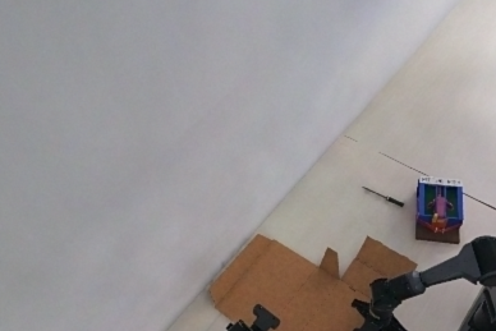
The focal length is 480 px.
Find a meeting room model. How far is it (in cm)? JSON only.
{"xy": [426, 228], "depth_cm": 155.7}
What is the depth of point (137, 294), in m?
1.215
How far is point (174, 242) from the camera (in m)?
1.242
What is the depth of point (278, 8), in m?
1.137
